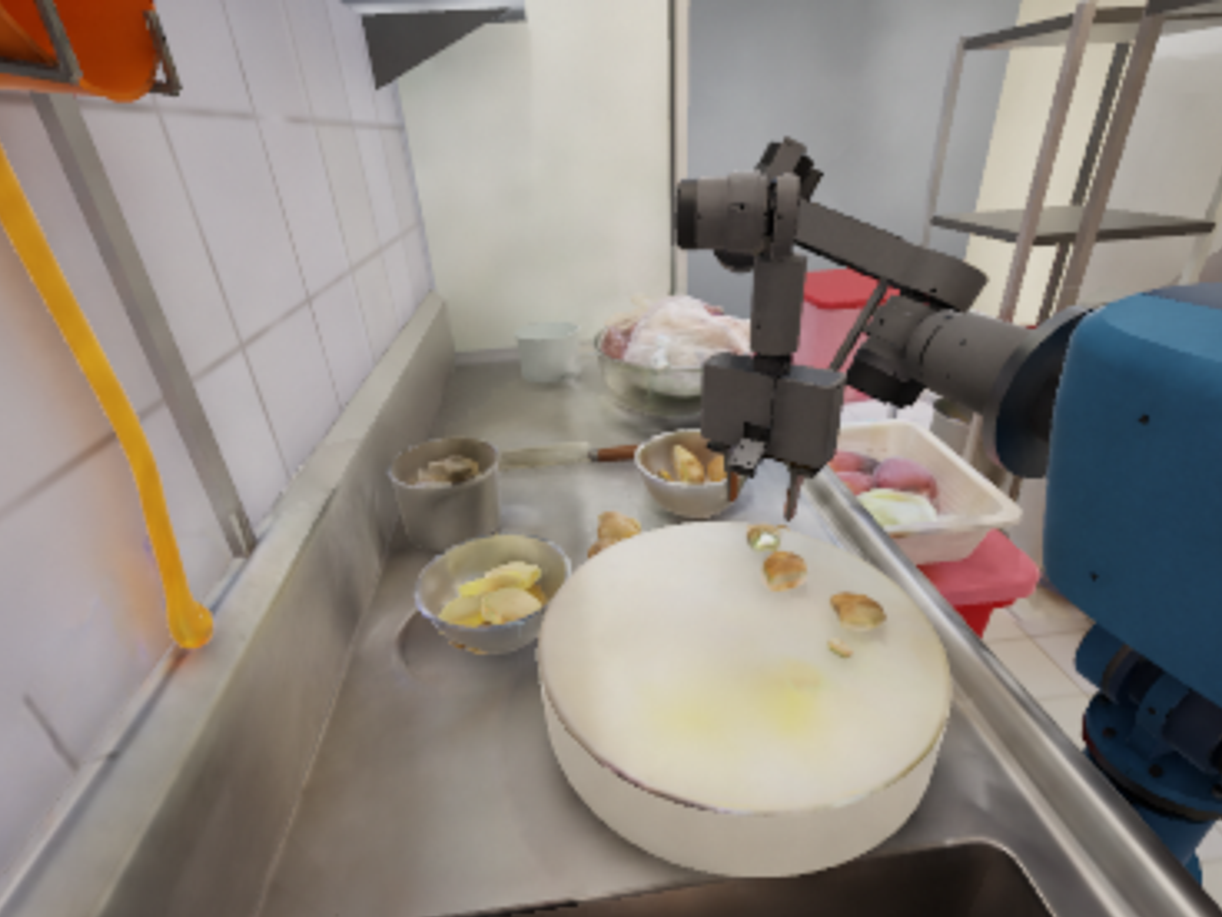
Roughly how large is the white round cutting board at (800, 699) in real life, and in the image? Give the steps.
Actual size: about 33.8 cm
Edges: (544, 699), (948, 699)
Size in the image = 948 - 544 = 404 px
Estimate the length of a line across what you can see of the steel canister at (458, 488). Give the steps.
Actual size: about 13.9 cm
Edges: (398, 506), (497, 477)
Size in the image = sqrt((497 - 398)^2 + (506 - 477)^2) = 103 px
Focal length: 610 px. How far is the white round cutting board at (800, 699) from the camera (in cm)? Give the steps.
Distance = focal length * actual size / size in the image = 610 * 33.8 / 404 = 51.0 cm
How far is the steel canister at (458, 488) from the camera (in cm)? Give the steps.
Distance = focal length * actual size / size in the image = 610 * 13.9 / 103 = 82.3 cm
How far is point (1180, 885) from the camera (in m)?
0.419
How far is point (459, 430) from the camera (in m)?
1.232
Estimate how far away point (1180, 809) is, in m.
0.514
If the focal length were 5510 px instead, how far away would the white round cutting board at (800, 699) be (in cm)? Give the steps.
Distance = focal length * actual size / size in the image = 5510 * 33.8 / 404 = 461.0 cm
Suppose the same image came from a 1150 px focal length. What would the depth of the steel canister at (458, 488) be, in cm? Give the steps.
Distance = focal length * actual size / size in the image = 1150 * 13.9 / 103 = 155.2 cm
